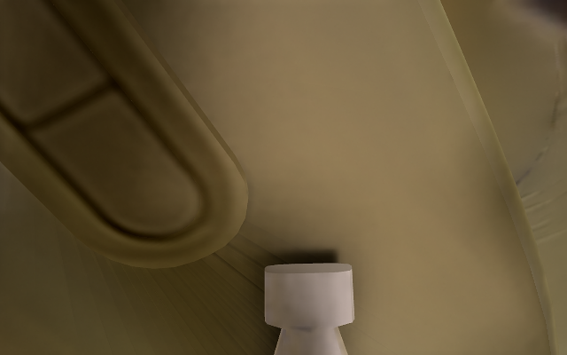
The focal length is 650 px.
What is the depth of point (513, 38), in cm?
83.8
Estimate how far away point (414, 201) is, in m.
0.151
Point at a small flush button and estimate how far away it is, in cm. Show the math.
Pixel: (117, 156)
Edges: (68, 106), (171, 234)
Apparent span = sqrt((171 - 68)^2 + (234 - 106)^2) = 164 px
Actual span ≈ 3.8 cm
Distance = focal length * actual span / apparent span = 650 * 3.8 / 164 = 15.1 cm
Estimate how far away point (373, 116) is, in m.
0.138
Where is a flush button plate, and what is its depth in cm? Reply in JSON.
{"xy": [226, 206], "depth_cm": 14.7}
